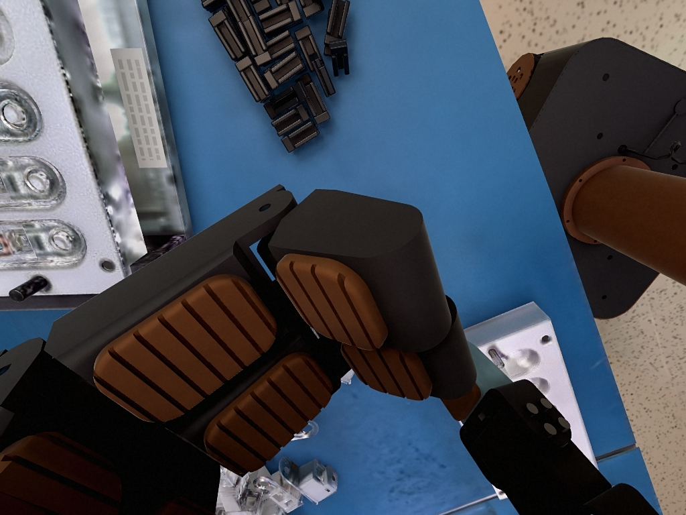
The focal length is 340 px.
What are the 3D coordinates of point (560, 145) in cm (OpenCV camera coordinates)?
(44.4, -22.8, 70.3)

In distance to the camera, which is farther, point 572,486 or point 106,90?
point 106,90

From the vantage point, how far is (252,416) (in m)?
0.066

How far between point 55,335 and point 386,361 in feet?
0.177

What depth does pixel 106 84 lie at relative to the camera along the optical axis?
16.0 centimetres

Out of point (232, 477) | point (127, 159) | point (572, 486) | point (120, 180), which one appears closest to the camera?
point (572, 486)

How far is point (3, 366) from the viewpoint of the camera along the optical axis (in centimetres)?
5.3

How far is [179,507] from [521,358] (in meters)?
0.210

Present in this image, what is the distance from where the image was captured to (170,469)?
0.218 ft

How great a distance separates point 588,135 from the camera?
2.280 feet

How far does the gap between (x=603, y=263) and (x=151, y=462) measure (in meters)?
0.992

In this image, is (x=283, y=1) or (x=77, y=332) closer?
(x=77, y=332)

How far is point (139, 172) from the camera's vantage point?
176 mm

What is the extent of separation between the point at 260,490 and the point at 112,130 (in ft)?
0.860

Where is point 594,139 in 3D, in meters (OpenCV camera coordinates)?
(0.511, -0.239, 0.699)

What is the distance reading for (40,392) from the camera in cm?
5.2

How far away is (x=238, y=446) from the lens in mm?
66
